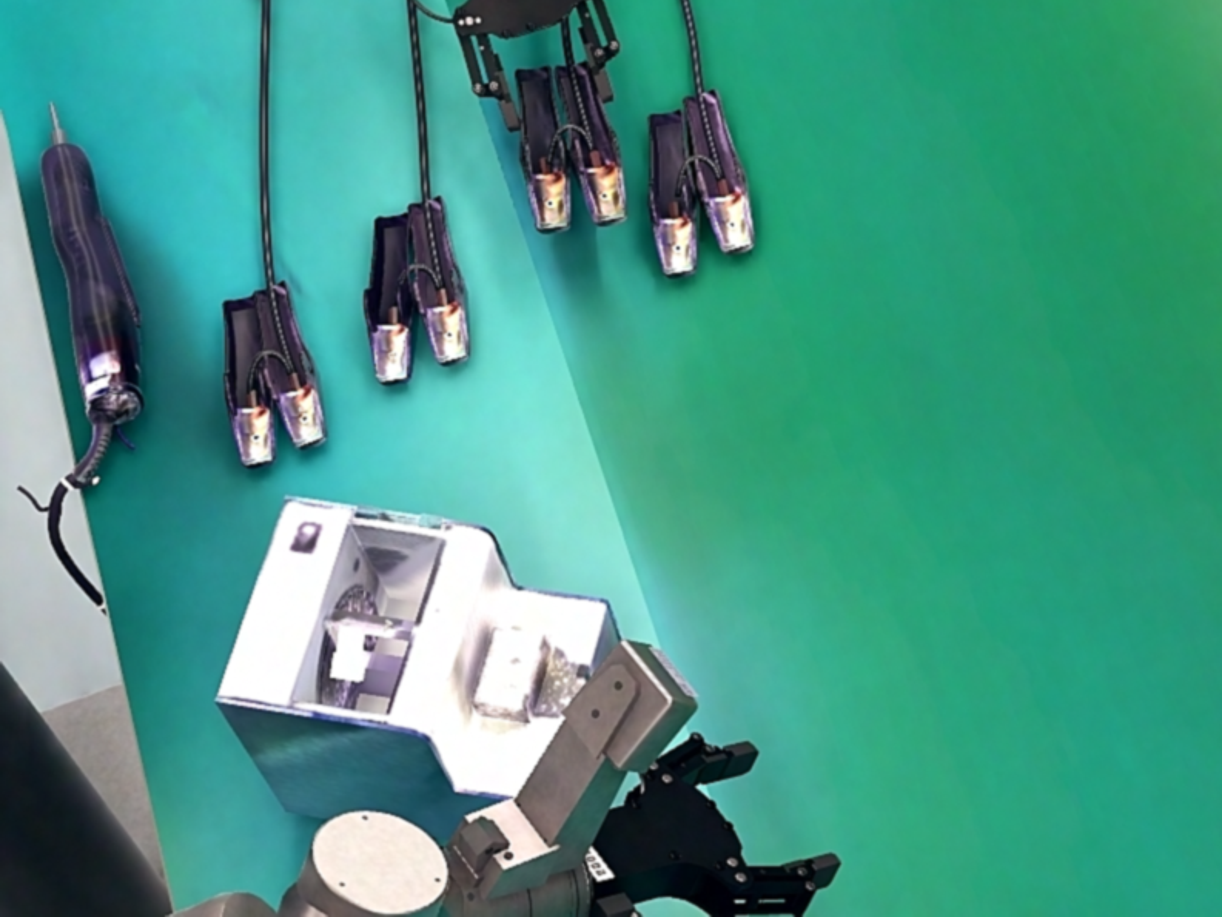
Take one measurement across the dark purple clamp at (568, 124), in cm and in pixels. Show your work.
True size ≈ 5.2 cm
Endpoints: (520, 133), (606, 118)
Size in the image = √((606 - 520)² + (133 - 118)²) = 87 px
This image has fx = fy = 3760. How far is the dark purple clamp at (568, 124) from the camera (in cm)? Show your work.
Depth = focal length · true size / size in the image = 3760 · 5.2 / 87 = 224.7 cm
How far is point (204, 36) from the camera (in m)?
2.398
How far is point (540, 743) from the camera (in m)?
2.004
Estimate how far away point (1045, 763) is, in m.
2.052
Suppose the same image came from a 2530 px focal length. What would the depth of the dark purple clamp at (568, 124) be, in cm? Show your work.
Depth = focal length · true size / size in the image = 2530 · 5.2 / 87 = 151.2 cm
